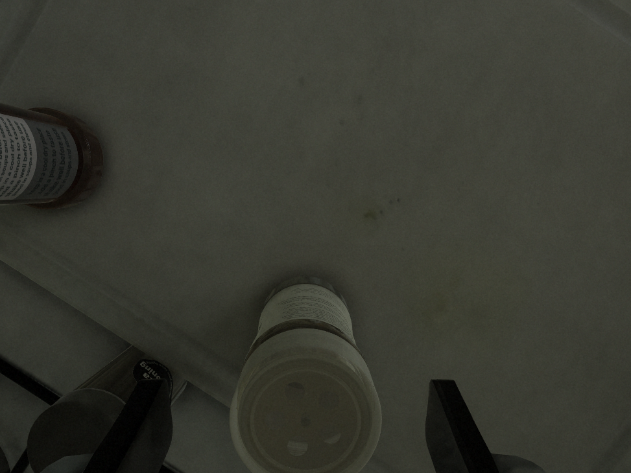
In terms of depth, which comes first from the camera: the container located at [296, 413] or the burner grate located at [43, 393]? the container
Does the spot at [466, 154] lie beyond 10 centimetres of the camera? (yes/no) yes
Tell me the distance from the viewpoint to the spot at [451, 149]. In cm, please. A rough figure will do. 22 centimetres
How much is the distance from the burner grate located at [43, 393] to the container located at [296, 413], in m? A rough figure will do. 0.24 metres
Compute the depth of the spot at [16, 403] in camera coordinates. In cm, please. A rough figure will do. 32 centimetres
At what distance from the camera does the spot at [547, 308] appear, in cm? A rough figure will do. 23 centimetres
